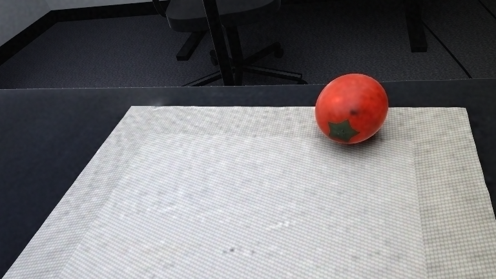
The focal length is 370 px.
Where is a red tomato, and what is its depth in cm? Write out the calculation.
Pixel: (342, 108)
Edge pixels: (315, 108), (388, 108)
Size in the image = 388 - 315 = 73 px
Physical size ≈ 5.2 cm
Depth = focal length × physical size / size in the image = 370 × 5.2 / 73 = 26.4 cm
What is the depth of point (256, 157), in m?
0.300
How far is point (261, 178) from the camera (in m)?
0.283
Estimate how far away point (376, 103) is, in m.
0.262
